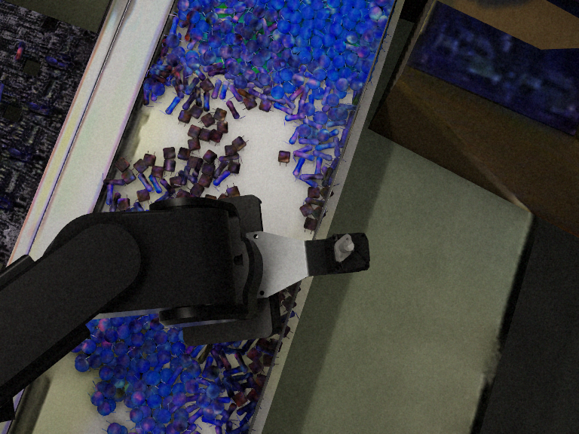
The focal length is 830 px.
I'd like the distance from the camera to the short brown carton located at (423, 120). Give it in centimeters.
76.2

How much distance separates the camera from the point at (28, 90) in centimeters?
71.6

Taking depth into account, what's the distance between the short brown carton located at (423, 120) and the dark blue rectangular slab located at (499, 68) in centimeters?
9.3

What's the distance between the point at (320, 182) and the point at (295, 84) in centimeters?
8.9

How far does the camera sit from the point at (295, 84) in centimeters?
72.1

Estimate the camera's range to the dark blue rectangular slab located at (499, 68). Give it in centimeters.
69.5

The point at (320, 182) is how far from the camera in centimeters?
71.5

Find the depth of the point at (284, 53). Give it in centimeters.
72.4

